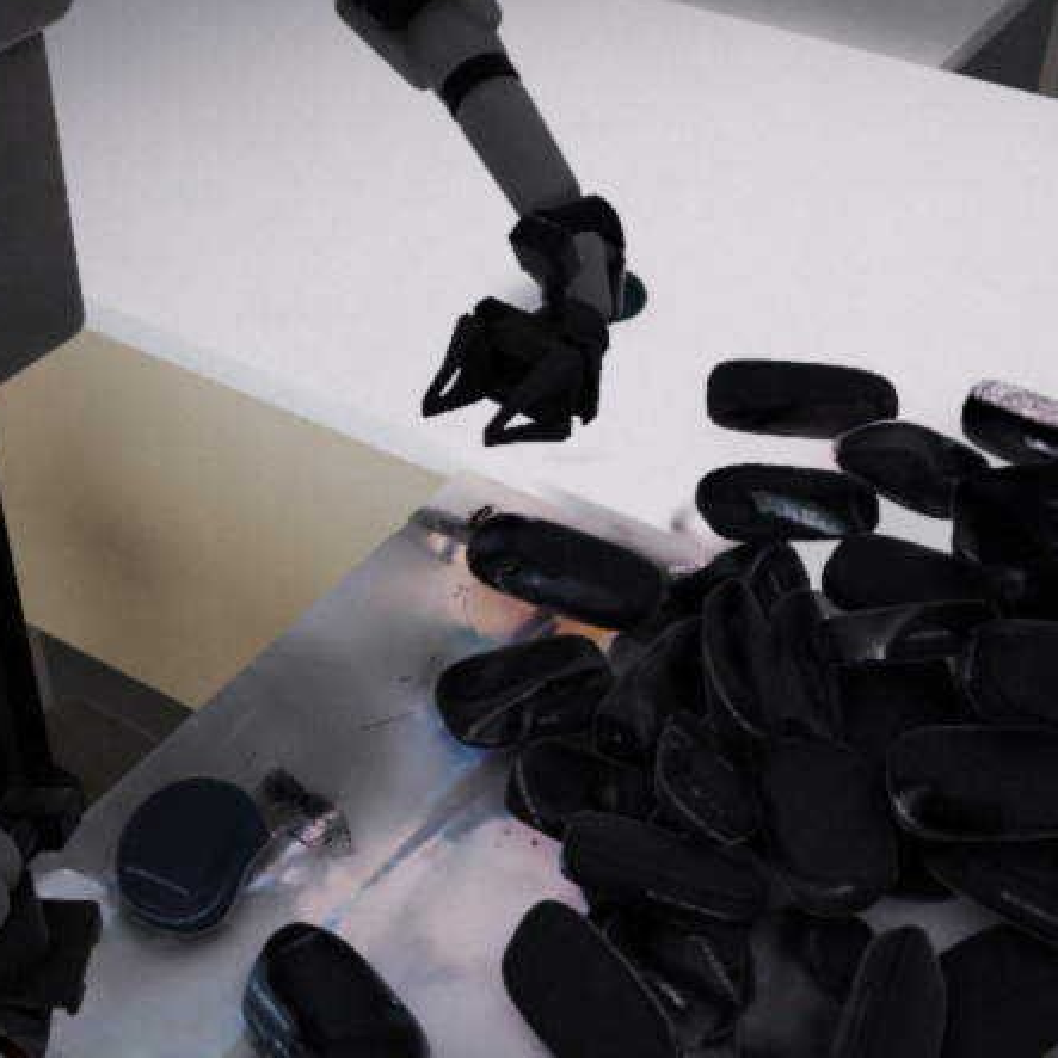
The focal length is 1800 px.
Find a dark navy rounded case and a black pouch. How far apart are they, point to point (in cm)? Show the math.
Dark navy rounded case: at (185, 834), depth ≈ 117.6 cm
Black pouch: at (825, 853), depth ≈ 110.5 cm
Offset across the image ≈ 40.2 cm
Depth offset = 117.6 - 110.5 = 7.1 cm
Straight-line distance = √(offset across the image² + depth offset²) = √(40.2² + 7.1²) = 40.8 cm
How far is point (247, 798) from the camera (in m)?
1.206
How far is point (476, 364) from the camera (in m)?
1.269
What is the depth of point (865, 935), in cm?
110.8
